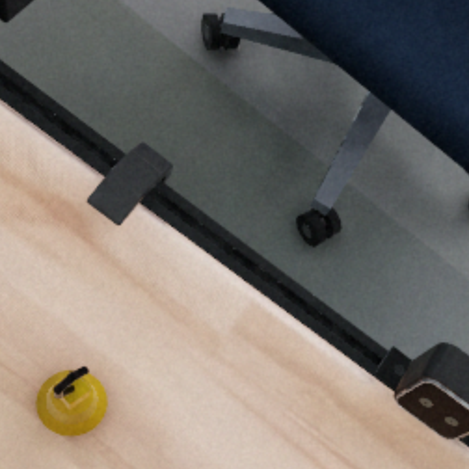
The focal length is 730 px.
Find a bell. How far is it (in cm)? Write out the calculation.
Location: (82, 408)
Edge pixels: (46, 427), (96, 378)
Apparent size = √((96 - 46)² + (427 - 378)²) = 70 px
Actual size ≈ 3.5 cm
Depth = focal length × actual size / apparent size = 730 × 3.5 / 70 = 36.5 cm
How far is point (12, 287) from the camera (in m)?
0.39
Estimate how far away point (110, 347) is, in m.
0.40
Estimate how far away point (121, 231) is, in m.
0.42
